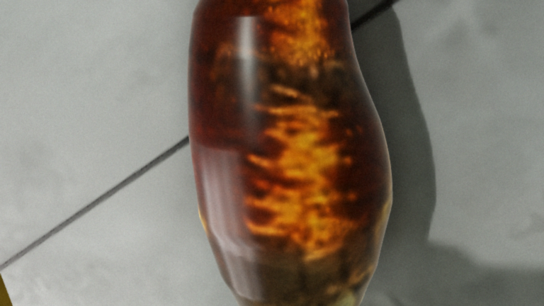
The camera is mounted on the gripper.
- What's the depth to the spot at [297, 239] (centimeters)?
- 10.5 cm
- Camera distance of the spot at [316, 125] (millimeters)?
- 101 mm
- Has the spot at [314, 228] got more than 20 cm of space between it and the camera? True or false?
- false
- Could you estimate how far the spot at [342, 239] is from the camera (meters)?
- 0.107 m
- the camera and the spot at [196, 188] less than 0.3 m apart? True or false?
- true
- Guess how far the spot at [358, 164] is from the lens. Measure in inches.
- 4.2 in
